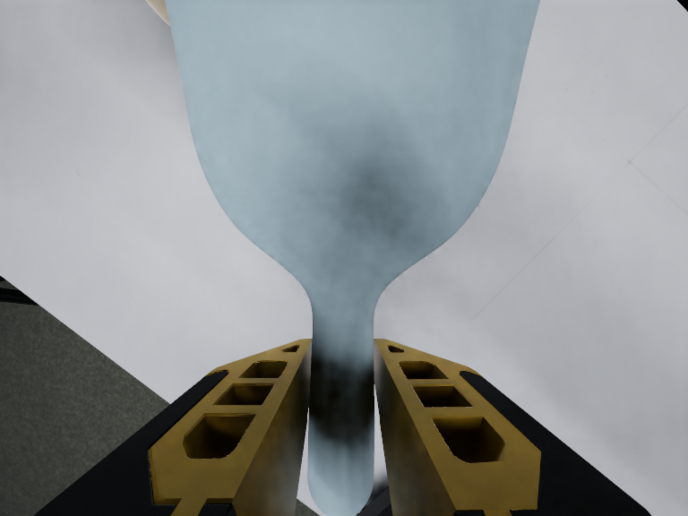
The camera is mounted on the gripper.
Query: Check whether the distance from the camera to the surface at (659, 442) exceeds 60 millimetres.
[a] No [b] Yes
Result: b
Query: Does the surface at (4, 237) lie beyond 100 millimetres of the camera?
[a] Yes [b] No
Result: a
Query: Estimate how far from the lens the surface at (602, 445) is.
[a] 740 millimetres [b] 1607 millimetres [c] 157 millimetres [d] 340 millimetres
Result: c
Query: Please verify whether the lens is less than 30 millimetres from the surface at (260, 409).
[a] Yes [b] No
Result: b
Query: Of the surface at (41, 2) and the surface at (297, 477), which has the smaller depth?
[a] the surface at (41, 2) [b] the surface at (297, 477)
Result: b
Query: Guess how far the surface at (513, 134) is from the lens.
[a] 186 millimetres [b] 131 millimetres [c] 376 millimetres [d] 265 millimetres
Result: b
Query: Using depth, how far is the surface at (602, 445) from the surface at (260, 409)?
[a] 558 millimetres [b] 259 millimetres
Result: b
